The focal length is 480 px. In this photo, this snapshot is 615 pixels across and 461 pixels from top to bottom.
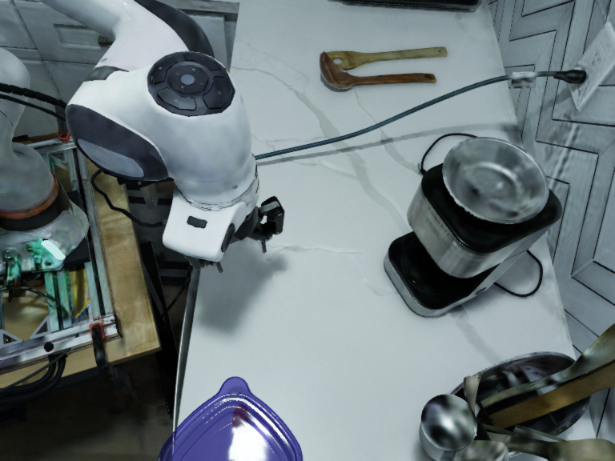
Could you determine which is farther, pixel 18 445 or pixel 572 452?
pixel 18 445

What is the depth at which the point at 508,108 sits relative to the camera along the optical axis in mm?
1074

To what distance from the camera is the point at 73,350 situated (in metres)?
0.92

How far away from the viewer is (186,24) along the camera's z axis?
485mm

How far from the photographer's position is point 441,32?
1184 millimetres

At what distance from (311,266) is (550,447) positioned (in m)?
0.45

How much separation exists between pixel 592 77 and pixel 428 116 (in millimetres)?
324

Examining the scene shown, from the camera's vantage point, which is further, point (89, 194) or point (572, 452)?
point (89, 194)

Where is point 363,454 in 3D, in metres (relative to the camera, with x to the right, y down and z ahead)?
(0.081, 0.328, 0.704)

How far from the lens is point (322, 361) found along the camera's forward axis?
0.77 m

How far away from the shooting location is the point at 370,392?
748 millimetres

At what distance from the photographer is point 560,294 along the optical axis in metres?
0.85

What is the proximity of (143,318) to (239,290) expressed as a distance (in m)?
0.28

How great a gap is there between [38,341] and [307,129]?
65.8 centimetres

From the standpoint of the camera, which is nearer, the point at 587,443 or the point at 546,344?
the point at 587,443

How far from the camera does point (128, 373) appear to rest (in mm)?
1611

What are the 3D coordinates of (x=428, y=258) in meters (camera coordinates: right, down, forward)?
(0.204, 0.048, 0.819)
